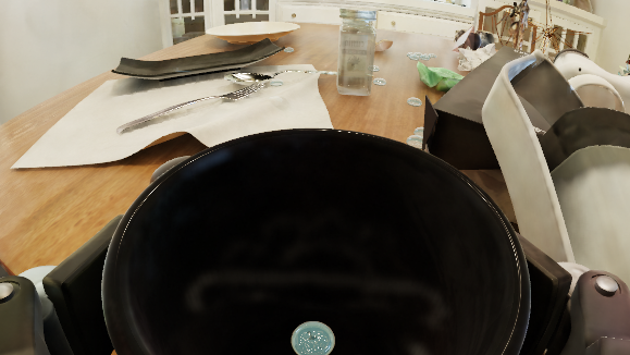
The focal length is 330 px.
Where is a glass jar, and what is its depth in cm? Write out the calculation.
Location: (362, 61)
Endpoints: (338, 56), (374, 59)
Apparent span = sqrt((374 - 338)**2 + (59 - 56)**2) = 36 px
Actual span ~ 4.2 cm
Depth = focal length * actual span / apparent span = 330 * 4.2 / 36 = 38.5 cm
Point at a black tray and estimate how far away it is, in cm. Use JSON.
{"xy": [177, 65], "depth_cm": 48.9}
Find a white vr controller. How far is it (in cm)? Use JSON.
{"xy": [590, 78], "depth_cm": 23.0}
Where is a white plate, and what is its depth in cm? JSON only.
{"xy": [243, 32], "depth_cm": 76.6}
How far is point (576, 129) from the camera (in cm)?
9.7
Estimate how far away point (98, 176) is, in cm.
24.0
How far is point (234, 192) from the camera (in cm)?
9.0
